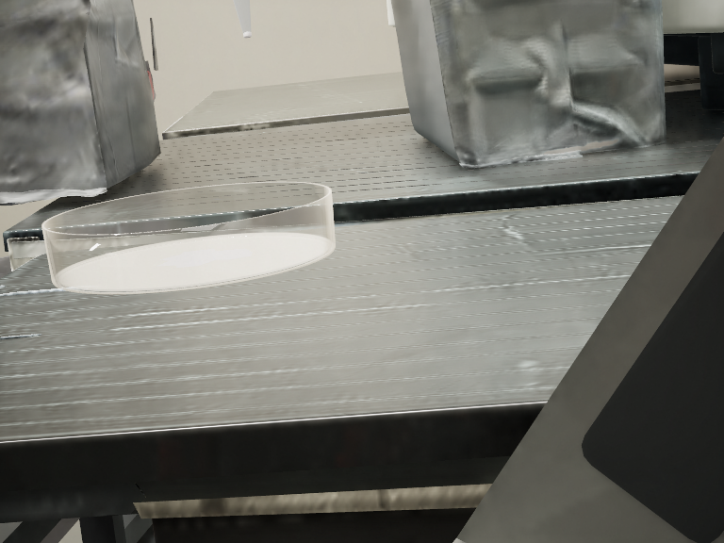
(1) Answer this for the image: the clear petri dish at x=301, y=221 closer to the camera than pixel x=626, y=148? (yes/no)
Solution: yes
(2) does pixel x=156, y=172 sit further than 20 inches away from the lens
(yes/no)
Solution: yes
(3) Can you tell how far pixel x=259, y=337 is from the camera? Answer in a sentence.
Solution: In camera coordinates, pixel x=259, y=337 has a depth of 18.8 inches.
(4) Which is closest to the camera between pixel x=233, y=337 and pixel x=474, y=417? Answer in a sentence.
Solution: Out of pixel x=233, y=337 and pixel x=474, y=417, closest to the camera is pixel x=474, y=417.
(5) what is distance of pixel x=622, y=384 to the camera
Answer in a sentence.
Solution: From the viewpoint of this photo, pixel x=622, y=384 is 8.4 inches away.
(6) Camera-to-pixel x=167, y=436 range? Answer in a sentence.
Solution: Pixel x=167, y=436 appears at a camera distance of 15.6 inches.
